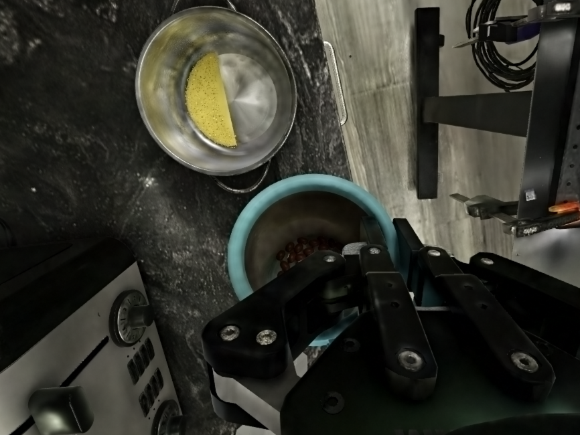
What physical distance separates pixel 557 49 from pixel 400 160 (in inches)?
30.97

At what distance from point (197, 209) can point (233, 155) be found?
7.0 centimetres

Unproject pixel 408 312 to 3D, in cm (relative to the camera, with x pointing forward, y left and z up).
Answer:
(8.3, -3.2, -2.5)

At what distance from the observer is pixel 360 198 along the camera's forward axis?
16.3cm

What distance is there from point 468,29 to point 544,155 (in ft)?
0.877

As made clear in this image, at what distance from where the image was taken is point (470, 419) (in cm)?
6.2

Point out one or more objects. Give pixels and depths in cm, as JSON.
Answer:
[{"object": "yellow speckled half-disc", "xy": [207, 85], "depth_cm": 28.9}, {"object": "silver pot", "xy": [269, 118], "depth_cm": 29.6}]

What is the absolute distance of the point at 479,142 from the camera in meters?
1.089

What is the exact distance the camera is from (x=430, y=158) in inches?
41.00

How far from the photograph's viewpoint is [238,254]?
0.156 m

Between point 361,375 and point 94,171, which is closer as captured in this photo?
point 361,375

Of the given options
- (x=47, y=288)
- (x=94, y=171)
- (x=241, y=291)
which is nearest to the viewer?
(x=241, y=291)

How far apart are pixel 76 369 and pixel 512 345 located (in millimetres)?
293

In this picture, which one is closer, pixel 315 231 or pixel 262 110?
pixel 315 231

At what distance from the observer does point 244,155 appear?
0.304m

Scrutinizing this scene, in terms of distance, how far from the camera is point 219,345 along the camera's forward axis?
0.271ft

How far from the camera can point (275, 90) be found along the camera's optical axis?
0.287 metres

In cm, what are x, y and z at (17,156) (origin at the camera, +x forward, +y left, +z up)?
(33.0, 25.9, 6.1)
